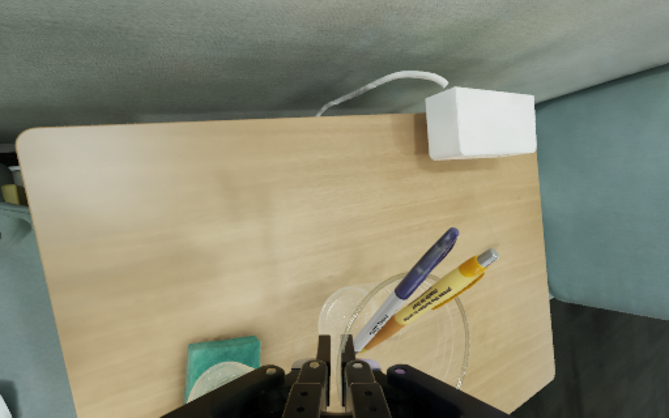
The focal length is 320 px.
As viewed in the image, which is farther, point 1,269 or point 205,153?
point 1,269

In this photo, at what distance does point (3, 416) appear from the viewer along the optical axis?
0.42 metres

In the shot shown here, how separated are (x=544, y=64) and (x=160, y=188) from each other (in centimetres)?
68.3

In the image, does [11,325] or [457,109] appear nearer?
[457,109]

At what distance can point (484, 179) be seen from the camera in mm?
479

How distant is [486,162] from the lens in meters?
0.48

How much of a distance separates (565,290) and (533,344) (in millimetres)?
556

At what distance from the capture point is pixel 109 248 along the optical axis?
0.26m

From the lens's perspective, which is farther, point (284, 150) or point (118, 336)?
point (284, 150)

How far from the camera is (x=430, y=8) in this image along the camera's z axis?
1.117 ft

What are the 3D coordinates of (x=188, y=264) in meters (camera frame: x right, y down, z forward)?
(-0.128, 0.049, 0.284)

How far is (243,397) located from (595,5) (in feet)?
1.81

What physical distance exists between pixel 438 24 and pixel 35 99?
1.622 ft

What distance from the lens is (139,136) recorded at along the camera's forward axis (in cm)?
26.5

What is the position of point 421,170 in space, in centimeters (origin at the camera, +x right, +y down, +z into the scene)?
(11.2, -5.0, 41.8)

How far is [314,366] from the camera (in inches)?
5.72

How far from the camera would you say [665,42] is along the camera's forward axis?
595mm
